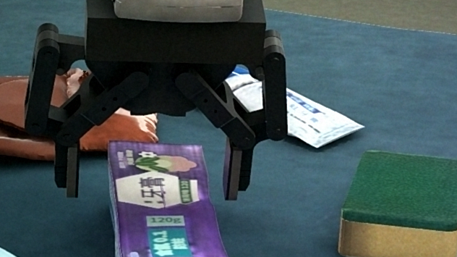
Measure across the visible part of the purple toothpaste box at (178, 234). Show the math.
True size ≈ 5.6 cm
Endpoints: (115, 236), (219, 233)
Apparent size = √((219 - 115)² + (236 - 233)²) = 104 px
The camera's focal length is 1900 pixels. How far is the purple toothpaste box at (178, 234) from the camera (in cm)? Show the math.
Depth = focal length · true size / apparent size = 1900 · 5.6 / 104 = 102.3 cm
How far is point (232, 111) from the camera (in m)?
1.069
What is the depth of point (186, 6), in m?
0.937
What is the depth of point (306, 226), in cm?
114.3
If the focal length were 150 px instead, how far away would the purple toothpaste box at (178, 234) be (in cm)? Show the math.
Depth = focal length · true size / apparent size = 150 · 5.6 / 104 = 8.1 cm
